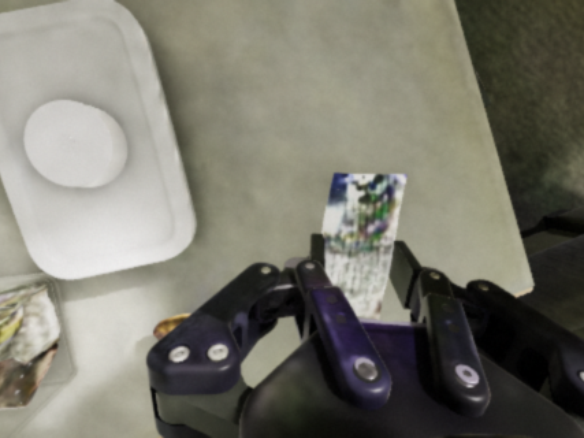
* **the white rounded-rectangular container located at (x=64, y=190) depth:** 19.4 centimetres
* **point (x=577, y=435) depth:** 6.0 centimetres
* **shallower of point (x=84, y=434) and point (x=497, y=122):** point (x=84, y=434)
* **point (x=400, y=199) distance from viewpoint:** 15.8 centimetres
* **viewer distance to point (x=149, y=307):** 23.5 centimetres
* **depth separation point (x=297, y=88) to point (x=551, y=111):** 41.3 centimetres
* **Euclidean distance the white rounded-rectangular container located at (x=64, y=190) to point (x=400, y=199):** 20.8 centimetres
